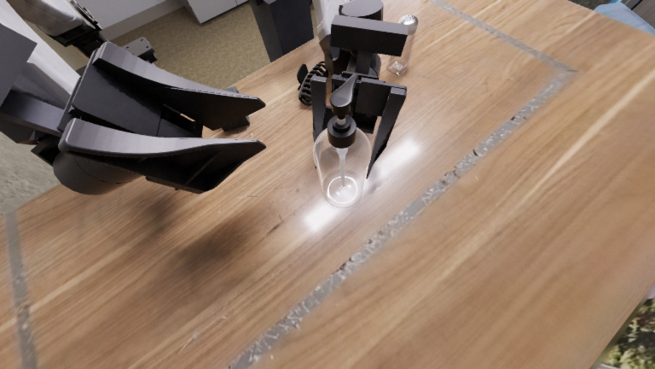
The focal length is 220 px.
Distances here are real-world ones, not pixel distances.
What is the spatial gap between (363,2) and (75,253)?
0.607m

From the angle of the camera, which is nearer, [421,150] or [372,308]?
[372,308]

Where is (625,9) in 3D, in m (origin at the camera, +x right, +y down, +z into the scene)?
(1.415, -0.828, 1.026)

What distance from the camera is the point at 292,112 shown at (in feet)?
1.480

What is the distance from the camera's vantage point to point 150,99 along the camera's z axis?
194 millimetres

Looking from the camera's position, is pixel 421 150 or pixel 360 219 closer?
pixel 360 219

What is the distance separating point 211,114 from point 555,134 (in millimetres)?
548

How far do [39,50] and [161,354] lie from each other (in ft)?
1.267

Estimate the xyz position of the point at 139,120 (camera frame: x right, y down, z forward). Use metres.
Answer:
(-0.157, -0.053, 0.181)

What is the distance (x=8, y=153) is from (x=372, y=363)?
1274mm

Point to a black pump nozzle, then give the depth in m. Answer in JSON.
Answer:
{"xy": [338, 134], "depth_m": 0.213}

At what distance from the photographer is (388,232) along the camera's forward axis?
13.32 inches

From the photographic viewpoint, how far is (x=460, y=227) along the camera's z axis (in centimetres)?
33.3

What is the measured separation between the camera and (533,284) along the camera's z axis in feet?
0.972

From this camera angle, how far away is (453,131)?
0.403m

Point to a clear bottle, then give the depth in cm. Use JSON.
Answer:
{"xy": [333, 169], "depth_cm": 24.0}

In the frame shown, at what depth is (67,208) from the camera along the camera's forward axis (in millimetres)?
400

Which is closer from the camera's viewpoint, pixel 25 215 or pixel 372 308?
pixel 372 308

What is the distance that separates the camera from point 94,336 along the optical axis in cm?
31.2
